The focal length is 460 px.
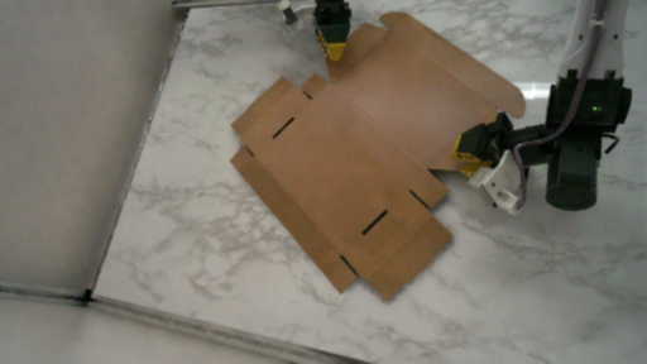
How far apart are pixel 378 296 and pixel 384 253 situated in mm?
70

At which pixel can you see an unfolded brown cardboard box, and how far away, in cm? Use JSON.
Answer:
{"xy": [422, 109], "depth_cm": 82.7}

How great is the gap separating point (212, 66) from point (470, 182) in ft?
2.19

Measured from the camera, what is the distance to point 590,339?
0.64 metres

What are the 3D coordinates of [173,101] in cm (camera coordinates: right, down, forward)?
(-34.3, -18.4, 105.6)

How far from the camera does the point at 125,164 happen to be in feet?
3.59

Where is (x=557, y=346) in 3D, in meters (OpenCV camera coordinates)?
(0.329, 0.231, 0.646)

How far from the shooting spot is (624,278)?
646 mm

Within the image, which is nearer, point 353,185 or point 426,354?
point 426,354

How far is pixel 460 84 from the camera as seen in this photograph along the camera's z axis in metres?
0.83

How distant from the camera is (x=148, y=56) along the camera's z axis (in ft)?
3.70

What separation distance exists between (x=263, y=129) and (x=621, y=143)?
0.62 meters

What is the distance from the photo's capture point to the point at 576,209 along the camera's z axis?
590mm

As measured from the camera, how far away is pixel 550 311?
2.176ft

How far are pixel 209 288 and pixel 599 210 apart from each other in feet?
2.19

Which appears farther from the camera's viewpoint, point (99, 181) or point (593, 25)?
point (99, 181)

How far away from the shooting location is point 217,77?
1.03 meters

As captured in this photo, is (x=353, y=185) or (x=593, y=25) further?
(x=353, y=185)
